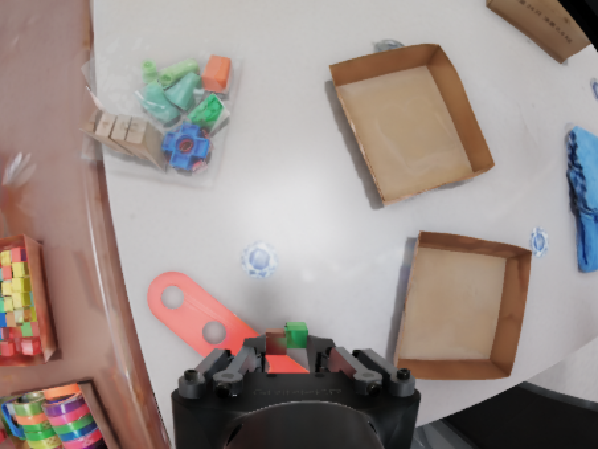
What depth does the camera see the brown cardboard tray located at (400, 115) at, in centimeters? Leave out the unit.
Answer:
33.0
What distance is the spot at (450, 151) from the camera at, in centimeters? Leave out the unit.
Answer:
33.1
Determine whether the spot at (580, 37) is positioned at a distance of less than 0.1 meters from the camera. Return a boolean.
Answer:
false
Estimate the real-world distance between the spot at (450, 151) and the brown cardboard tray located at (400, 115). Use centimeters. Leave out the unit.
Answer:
6.4
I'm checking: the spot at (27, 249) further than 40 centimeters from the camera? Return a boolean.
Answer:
false
